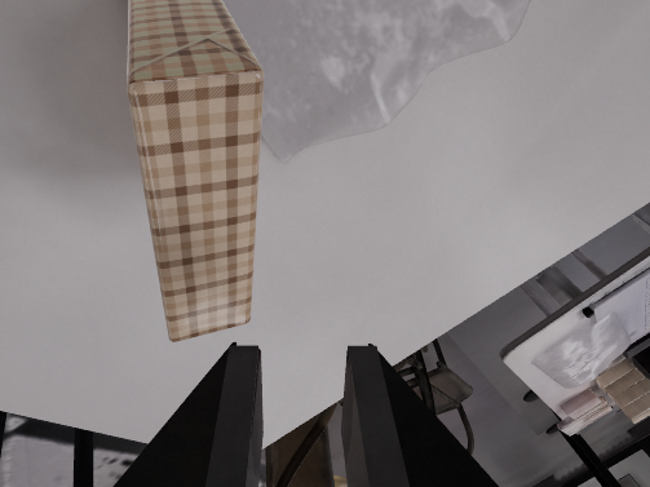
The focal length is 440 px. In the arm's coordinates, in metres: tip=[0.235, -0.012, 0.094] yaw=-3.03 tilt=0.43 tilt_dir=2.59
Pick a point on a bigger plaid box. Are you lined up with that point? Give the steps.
Bigger plaid box: at (204, 198)
Going straight down, the gripper lands at: (242, 235)
Gap right in the image ≈ -0.010 m
Gap up in the image ≈ 0.017 m
Image right, in the arm's axes = (cos(yaw), sin(yaw)) = (cos(-3.03), sin(-3.03)) = (-0.994, -0.111)
Image up, in the arm's axes = (-sin(yaw), cos(yaw)) = (0.111, -0.994)
Move = gap right × image right + gap up × image up = -0.010 × (-0.994, -0.111) + 0.017 × (0.111, -0.994) = (0.012, -0.016) m
Target = tip + move = (0.235, -0.012) + (0.012, -0.016) = (0.247, -0.028) m
Distance to move = √(0.012² + (-0.016)²) = 0.02000 m
Lined up (within 0.02 m)? 0.02000 ≥ 0.02, so no
